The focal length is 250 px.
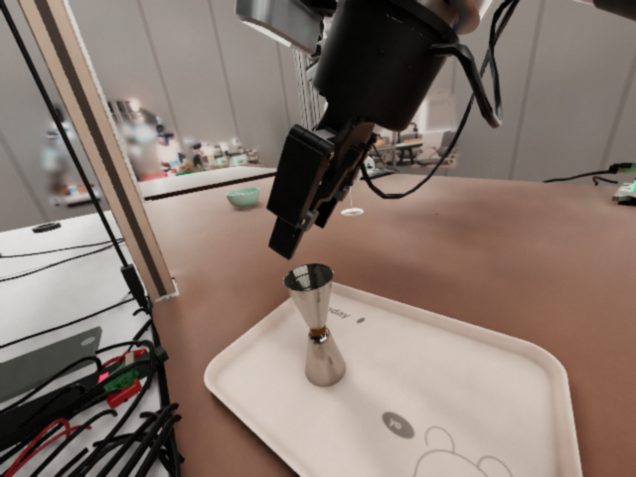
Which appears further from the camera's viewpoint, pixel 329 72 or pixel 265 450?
pixel 265 450

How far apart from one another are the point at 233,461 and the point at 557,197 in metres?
0.963

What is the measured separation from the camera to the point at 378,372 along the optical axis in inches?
10.26

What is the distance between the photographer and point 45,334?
398 mm

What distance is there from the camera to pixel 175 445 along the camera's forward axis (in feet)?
0.695

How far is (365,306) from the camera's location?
0.359m

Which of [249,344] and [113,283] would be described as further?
[113,283]

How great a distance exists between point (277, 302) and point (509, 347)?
0.300m

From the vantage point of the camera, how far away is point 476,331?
28.2cm

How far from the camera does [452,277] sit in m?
0.408

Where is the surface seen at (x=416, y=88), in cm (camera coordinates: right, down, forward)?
(5.8, -8.8, 14.6)

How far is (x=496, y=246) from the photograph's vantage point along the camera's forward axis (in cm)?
48.6

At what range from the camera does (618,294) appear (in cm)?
33.1

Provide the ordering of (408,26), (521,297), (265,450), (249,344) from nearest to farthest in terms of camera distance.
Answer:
(408,26) < (265,450) < (249,344) < (521,297)

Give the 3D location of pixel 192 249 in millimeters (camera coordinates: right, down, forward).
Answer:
(-329, 30, 650)

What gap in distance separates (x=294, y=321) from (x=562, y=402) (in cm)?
27.5

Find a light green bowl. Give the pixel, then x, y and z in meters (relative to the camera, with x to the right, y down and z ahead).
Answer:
[236, 199], at (-0.320, -0.153, 0.967)

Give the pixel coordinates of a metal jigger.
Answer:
(312, 276)

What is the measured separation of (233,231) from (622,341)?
77.6cm
